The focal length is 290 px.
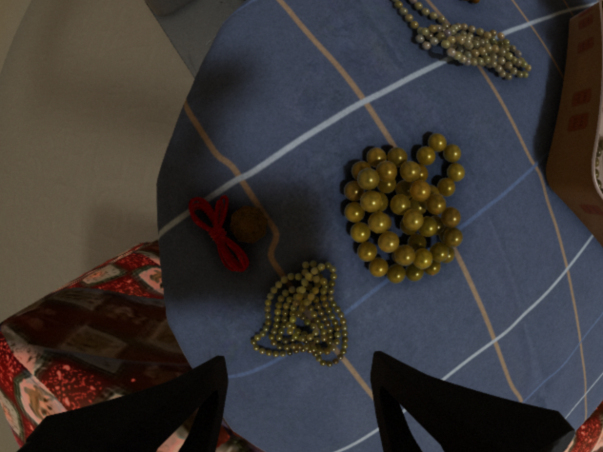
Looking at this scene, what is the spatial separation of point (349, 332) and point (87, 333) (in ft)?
1.116

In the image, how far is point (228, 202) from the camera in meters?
0.157

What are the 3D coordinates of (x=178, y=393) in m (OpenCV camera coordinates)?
(-0.032, 0.043, 0.061)

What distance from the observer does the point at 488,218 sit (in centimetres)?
16.1

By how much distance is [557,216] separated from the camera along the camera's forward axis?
16.1cm

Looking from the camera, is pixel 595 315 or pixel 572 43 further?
pixel 595 315

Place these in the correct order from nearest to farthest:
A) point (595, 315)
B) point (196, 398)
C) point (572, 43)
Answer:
point (196, 398) < point (572, 43) < point (595, 315)

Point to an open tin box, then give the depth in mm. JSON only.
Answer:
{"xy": [588, 196], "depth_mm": 126}

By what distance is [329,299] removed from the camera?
0.532 ft

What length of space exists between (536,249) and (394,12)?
195 mm

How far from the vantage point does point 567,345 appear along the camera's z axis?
169 mm

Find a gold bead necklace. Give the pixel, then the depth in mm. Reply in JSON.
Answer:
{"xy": [405, 252], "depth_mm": 140}

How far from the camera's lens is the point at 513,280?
16.4cm

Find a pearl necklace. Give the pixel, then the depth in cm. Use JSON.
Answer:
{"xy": [450, 42], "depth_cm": 13.2}

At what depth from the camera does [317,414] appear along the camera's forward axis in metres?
0.175

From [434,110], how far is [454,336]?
0.148 meters

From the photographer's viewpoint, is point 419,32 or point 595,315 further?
point 595,315

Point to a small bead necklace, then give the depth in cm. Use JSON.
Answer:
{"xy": [331, 316], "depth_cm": 16.3}

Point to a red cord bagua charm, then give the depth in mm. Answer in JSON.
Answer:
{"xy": [220, 234], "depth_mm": 156}

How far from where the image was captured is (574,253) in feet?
0.538

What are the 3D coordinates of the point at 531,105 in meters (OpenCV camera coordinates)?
(0.170, -0.089, 0.152)

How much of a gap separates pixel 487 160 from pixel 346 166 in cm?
9.6
